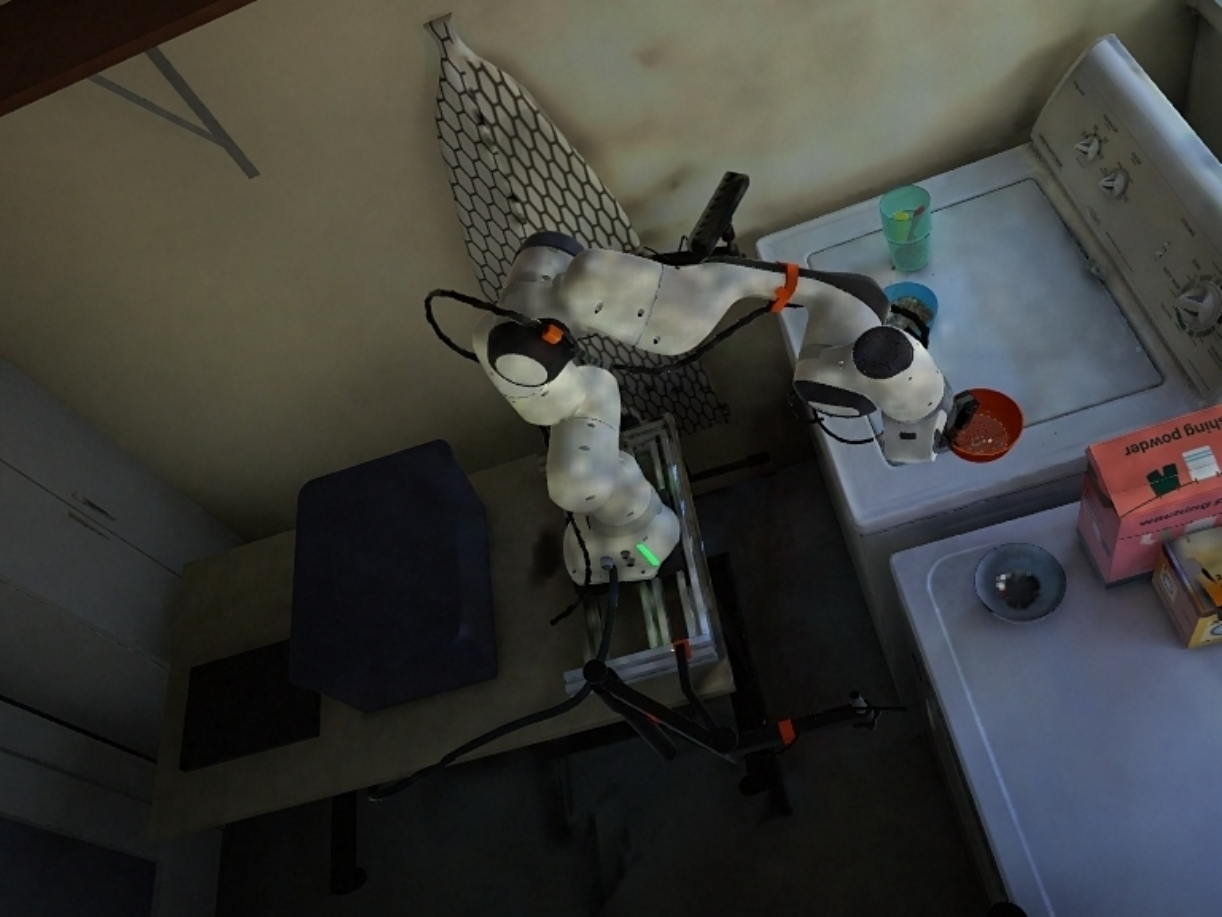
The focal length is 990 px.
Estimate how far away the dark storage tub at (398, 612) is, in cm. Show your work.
Real size: about 47.1 cm
Opposite edges: (376, 458), (396, 705)
Apparent size = sqrt((396 - 376)^2 + (705 - 458)^2) = 248 px
Distance from the camera = focal length * real size / apparent size = 990 * 47.1 / 248 = 188.0 cm
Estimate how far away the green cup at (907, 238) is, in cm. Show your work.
Real size: about 14.9 cm
Opposite edges: (903, 186), (910, 270)
Apparent size = sqrt((910 - 903)^2 + (270 - 186)^2) = 84 px
Distance from the camera = focal length * real size / apparent size = 990 * 14.9 / 84 = 175.6 cm
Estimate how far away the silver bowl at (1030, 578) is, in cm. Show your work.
Real size: about 11.7 cm
Opposite edges: (991, 611), (1050, 552)
Apparent size = sqrt((1050 - 991)^2 + (611 - 552)^2) = 83 px
Distance from the camera = focal length * real size / apparent size = 990 * 11.7 / 83 = 139.6 cm
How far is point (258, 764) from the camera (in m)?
1.90
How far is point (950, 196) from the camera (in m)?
1.87
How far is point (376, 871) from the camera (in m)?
2.50
